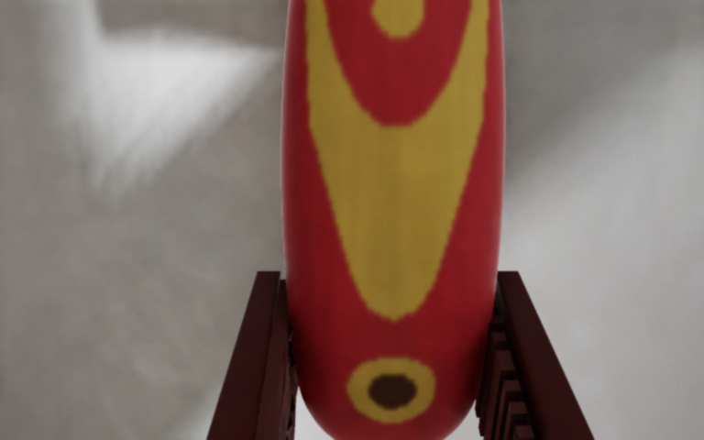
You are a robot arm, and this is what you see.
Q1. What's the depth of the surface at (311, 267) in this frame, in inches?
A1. 3.8 in

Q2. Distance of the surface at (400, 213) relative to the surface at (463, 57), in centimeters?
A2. 2.1 cm

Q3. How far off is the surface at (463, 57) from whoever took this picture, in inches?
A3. 3.3 in

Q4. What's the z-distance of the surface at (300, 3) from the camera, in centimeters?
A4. 8.5 cm

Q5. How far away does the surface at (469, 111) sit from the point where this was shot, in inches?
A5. 3.4 in

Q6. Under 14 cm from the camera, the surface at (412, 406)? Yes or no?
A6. Yes

